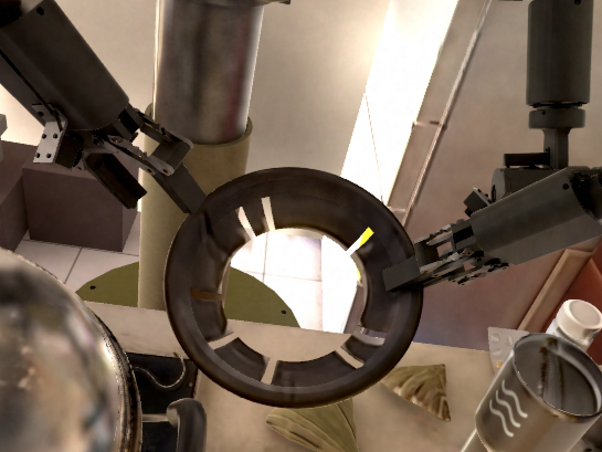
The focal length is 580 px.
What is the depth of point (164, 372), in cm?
67.3
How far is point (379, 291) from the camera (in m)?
0.62
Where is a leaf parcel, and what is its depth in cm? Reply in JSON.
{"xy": [431, 400], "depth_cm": 68.4}
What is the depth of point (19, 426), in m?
0.30
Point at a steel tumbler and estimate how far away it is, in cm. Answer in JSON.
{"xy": [515, 411], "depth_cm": 54.9}
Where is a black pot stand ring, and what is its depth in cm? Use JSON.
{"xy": [302, 209], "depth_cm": 65.4}
